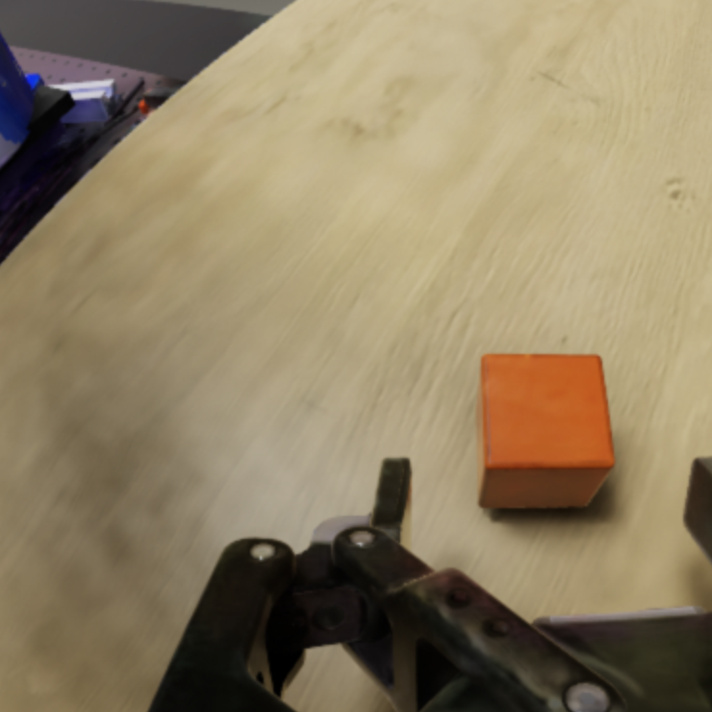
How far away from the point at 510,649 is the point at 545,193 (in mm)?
245

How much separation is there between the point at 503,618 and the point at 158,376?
0.653ft

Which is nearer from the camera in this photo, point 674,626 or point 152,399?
point 674,626

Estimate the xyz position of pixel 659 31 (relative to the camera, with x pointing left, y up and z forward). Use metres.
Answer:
(-0.202, 0.228, 0.355)

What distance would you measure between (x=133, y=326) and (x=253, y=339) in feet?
0.191

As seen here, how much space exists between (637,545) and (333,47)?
33.4 centimetres

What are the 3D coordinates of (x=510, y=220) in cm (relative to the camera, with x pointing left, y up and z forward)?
(-6.9, 6.2, 27.2)

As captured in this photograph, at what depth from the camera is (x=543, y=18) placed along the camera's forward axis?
36.8 centimetres

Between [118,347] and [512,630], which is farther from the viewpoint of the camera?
[118,347]

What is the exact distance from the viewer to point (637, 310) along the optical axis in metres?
0.240

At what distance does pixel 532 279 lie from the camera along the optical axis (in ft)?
0.833

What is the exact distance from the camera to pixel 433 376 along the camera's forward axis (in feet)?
0.773

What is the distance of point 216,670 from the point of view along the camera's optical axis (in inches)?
3.15

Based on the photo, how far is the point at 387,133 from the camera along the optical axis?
0.313 m

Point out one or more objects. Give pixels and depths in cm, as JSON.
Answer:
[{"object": "orange block", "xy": [526, 414], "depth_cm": 17.9}]

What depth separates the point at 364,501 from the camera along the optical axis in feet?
0.699

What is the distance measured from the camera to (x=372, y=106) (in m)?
0.327
